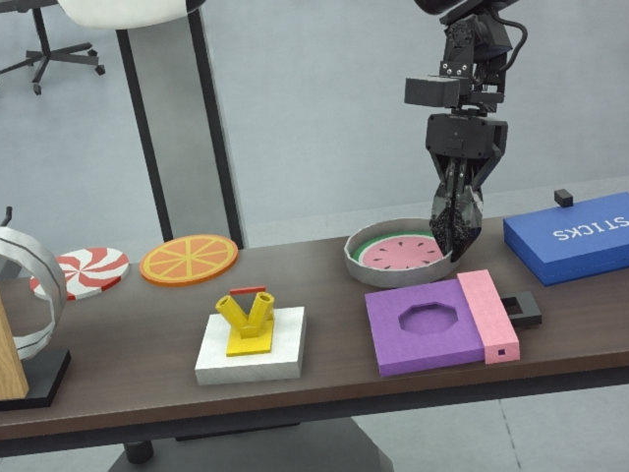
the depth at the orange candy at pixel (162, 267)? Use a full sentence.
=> The camera sees the orange candy at pixel (162, 267) at a depth of 133 cm.
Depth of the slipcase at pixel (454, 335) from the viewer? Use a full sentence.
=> The camera is separated from the slipcase at pixel (454, 335) by 108 cm.
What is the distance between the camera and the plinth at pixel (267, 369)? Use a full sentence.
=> The z-distance from the camera to the plinth at pixel (267, 369) is 107 cm.
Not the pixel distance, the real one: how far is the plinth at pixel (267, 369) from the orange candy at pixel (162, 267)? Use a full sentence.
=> As the crow flies, the plinth at pixel (267, 369) to the orange candy at pixel (162, 267) is 31 cm.
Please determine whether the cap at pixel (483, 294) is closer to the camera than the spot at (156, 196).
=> yes
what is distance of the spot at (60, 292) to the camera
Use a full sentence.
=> The photo places the spot at (60, 292) at a depth of 108 cm.
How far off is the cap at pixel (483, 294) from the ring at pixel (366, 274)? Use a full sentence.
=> The vector from the ring at pixel (366, 274) to the cap at pixel (483, 294) has a length of 16 cm.
